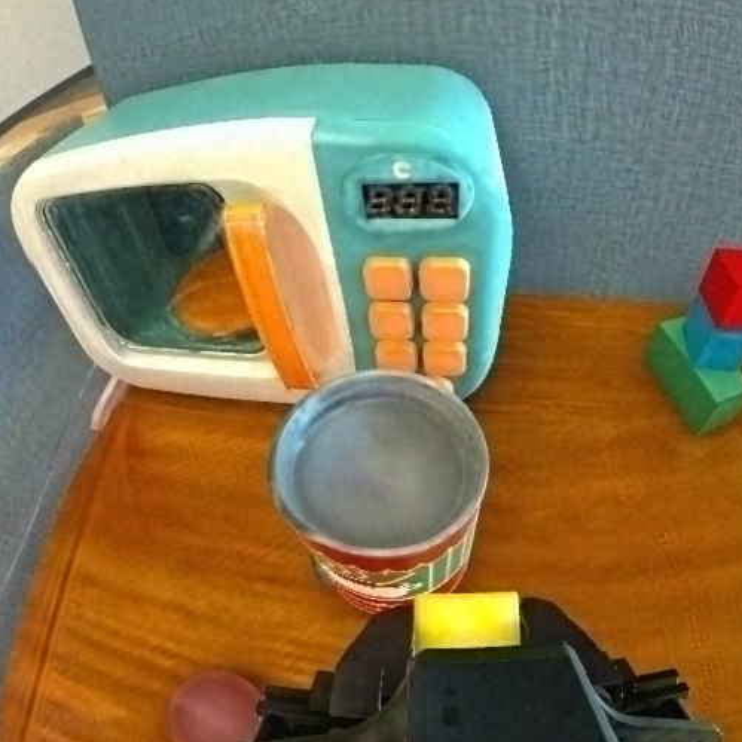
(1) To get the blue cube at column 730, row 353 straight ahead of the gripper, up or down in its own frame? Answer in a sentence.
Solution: Move up.
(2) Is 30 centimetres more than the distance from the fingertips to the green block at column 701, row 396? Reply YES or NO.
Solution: YES.
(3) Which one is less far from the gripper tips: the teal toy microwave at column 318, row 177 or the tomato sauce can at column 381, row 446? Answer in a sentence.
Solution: Go with the tomato sauce can.
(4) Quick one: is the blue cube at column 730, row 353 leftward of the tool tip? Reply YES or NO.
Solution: NO.
